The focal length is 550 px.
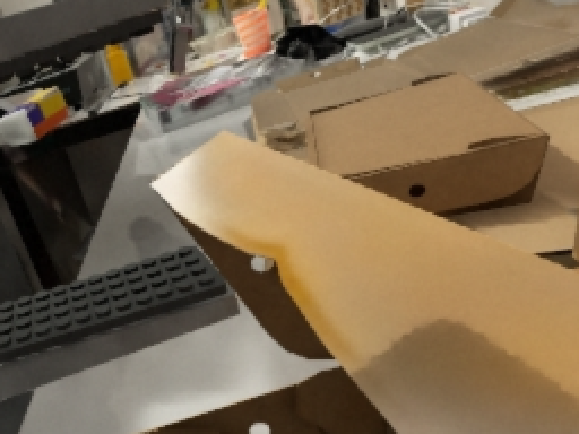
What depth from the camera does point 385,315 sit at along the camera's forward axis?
100 millimetres

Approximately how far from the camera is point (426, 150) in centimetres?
41.2

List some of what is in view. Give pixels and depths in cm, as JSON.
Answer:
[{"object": "flattened cardboard boxes", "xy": [539, 37], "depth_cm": 76.3}]

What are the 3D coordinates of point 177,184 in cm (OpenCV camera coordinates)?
(-4.0, -1.1, 18.9)

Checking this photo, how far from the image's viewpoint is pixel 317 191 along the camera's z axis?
143 millimetres

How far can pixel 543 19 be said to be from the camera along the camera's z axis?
801mm

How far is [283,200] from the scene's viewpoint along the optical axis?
0.147m

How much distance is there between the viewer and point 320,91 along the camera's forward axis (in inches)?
32.48

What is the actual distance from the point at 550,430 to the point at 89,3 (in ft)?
0.254

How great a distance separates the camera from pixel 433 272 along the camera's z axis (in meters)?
0.105

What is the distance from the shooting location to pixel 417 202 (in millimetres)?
404

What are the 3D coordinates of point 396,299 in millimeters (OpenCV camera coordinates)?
(14, 13, 102)
